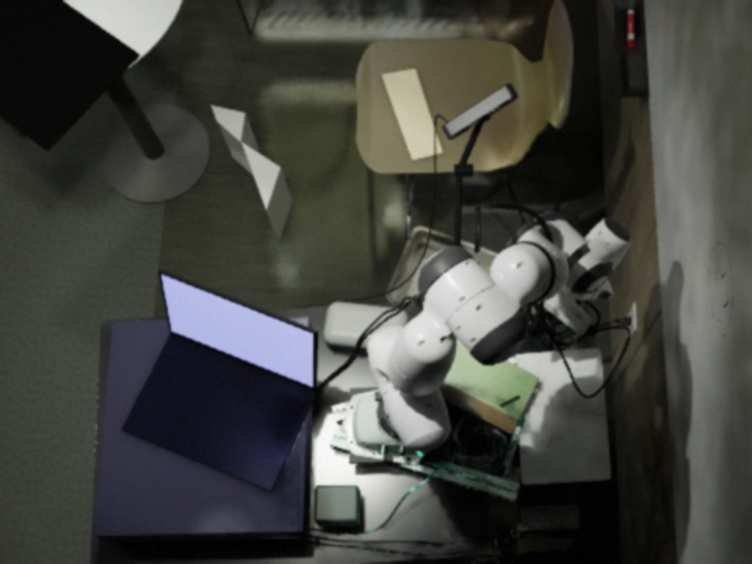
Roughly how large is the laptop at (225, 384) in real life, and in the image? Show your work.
Physical span ~ 35.6 cm
Edge pixels: (158, 358), (306, 416)
Apparent span = sqrt((306 - 158)**2 + (416 - 358)**2) = 159 px
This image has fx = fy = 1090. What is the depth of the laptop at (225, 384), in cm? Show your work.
Distance = focal length * physical span / apparent span = 1090 * 35.6 / 159 = 244.1 cm
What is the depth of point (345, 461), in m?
2.46
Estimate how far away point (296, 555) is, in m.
2.38
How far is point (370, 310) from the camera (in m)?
2.47
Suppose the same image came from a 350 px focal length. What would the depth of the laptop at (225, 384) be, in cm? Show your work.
Distance = focal length * physical span / apparent span = 350 * 35.6 / 159 = 78.4 cm
